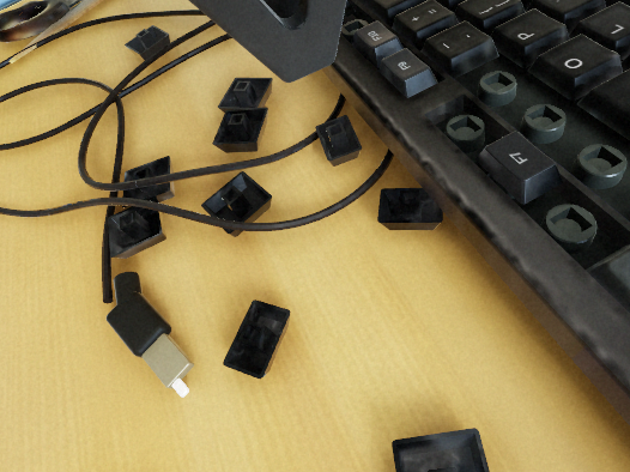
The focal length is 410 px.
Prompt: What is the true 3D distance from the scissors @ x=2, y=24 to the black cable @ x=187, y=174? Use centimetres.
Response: Around 23.3 centimeters, point to point.

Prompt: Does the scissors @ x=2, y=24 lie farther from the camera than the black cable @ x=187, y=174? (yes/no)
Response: yes

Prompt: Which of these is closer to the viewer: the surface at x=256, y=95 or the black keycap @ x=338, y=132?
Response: The black keycap @ x=338, y=132, it seems.

